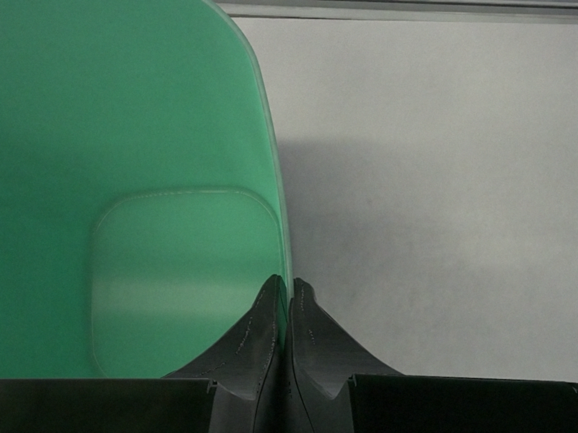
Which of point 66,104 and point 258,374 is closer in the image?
point 258,374

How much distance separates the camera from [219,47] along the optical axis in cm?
15.0

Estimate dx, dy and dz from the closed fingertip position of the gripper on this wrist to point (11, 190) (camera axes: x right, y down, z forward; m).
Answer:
(-0.184, -0.037, 0.142)

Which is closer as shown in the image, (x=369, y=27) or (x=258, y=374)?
(x=258, y=374)

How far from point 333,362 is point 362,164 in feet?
1.069

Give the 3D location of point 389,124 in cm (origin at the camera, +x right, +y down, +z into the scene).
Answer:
(9.1, -8.3, 38.8)

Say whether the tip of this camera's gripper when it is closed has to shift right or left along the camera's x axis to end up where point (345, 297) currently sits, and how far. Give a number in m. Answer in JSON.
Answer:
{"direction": "right", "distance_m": 0.050}

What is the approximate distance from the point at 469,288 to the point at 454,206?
74 millimetres

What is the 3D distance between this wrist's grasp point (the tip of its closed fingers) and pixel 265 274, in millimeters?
235

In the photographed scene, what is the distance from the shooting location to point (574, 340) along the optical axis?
37.0cm

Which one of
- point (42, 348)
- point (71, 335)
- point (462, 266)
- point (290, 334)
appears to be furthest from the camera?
point (462, 266)

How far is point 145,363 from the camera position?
0.368 m

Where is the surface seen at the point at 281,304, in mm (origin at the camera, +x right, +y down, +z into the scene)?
(-2, 27, 132)

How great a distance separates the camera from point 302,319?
9.8 centimetres

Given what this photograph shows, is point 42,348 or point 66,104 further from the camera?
point 42,348

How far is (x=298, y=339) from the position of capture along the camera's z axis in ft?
0.283

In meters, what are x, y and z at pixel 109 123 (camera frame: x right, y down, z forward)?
(-0.104, -0.054, 0.249)

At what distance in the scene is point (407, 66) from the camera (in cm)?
39.1

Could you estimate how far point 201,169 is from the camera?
33.7cm

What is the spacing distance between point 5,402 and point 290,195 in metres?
0.358

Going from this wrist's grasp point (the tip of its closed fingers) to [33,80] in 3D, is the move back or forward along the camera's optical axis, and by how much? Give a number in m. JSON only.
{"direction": "forward", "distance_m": 0.057}

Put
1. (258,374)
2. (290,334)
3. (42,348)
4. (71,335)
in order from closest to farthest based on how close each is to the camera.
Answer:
(258,374) → (290,334) → (42,348) → (71,335)

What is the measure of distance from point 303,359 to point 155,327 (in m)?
0.328

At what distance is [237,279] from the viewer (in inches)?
14.74

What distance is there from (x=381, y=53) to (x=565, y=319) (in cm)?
28.6

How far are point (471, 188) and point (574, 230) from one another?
0.095 meters

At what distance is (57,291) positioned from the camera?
1.114ft
